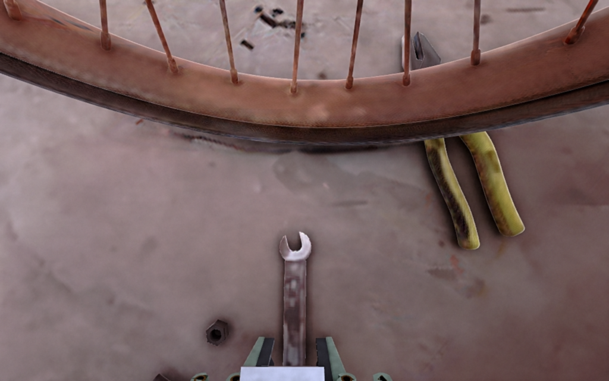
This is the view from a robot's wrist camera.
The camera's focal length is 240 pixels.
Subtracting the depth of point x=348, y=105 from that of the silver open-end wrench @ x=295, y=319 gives 0.036 m.
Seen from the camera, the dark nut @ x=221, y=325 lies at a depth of 0.198 m.
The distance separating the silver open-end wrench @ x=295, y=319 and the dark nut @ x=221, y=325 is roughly 0.060 m.
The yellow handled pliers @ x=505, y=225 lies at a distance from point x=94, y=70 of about 0.312 m.
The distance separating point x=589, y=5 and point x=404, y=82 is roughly 0.078 m.
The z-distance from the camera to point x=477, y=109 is 0.147 m.
